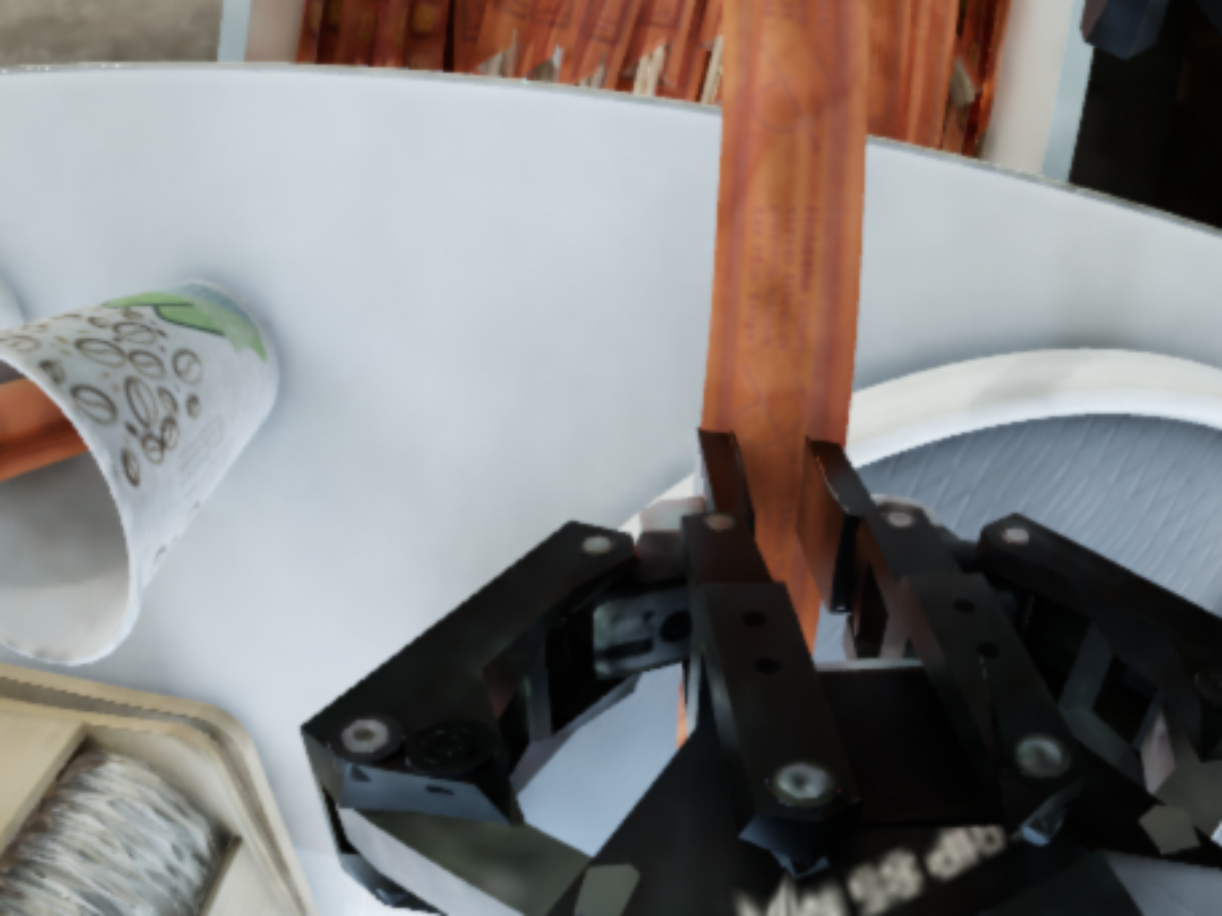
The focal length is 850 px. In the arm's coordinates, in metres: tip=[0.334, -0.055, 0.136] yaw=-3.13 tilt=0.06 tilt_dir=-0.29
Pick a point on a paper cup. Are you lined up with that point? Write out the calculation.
Paper cup: at (170, 415)
Going straight down, the gripper lands at: (728, 341)
Error right in the image ~ -0.145 m
Error up in the image ~ 0.003 m
Image right, in the arm's axes = (cos(yaw), sin(yaw)) = (cos(-3.13), sin(-3.13)) = (-1.000, -0.012)
Image up, in the arm's axes = (-sin(yaw), cos(yaw)) = (0.012, -1.000)
Move = error right * image right + error up * image up = -0.145 * (-1.000, -0.012) + 0.003 * (0.012, -1.000) = (0.145, -0.001) m
Goal = tip + move = (0.334, -0.055) + (0.145, -0.001) = (0.479, -0.056) m
Length of the move = sqrt(0.145**2 + (-0.001)**2) = 0.145 m
Lined up (within 0.02 m)? 0.145 >= 0.02, so no
